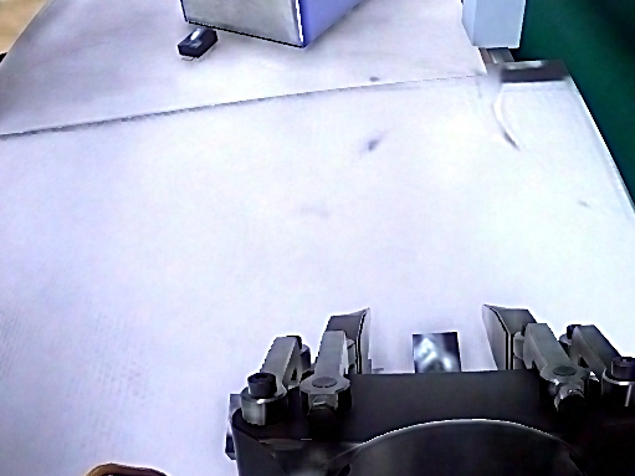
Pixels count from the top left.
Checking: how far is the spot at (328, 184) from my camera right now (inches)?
about 12.8 inches

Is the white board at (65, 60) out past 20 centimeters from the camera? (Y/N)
Y

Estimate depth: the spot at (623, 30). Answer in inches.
about 16.9 inches

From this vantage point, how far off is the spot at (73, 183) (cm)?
about 35.6 centimeters

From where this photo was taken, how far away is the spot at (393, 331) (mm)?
about 259 millimeters

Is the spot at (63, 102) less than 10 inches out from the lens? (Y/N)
N

